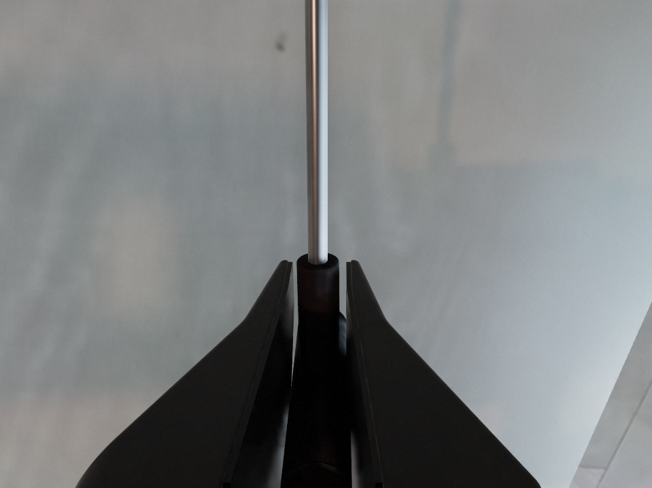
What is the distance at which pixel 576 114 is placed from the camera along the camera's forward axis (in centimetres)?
23.4

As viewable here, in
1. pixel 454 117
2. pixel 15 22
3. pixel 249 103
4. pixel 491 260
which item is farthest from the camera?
pixel 491 260

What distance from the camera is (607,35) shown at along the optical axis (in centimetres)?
22.5

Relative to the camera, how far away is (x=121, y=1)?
0.594 feet

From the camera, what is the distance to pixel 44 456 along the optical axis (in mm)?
229

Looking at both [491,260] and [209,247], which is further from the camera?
[491,260]

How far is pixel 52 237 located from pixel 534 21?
17.9 cm

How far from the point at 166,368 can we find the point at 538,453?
0.607 ft

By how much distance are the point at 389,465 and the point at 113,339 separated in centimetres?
15.8

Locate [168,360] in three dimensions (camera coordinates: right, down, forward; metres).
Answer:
(-0.058, 0.043, 0.228)

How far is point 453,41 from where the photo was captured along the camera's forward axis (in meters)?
0.211

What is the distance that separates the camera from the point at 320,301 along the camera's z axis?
0.407 ft

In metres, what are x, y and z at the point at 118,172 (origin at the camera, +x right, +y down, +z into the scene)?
(-0.066, -0.023, 0.199)

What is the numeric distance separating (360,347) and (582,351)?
0.672ft

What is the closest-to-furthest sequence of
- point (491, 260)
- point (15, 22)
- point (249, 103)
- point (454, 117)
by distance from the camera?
point (15, 22) → point (249, 103) → point (454, 117) → point (491, 260)

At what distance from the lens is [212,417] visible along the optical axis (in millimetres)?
94

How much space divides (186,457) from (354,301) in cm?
5.1

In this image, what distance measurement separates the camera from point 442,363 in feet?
0.860

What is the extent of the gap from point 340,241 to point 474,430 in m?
0.142

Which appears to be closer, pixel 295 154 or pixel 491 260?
pixel 295 154

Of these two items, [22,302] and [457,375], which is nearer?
[22,302]

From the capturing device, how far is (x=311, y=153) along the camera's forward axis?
0.376 feet

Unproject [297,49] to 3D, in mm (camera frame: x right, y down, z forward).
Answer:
(-9, -62, 199)
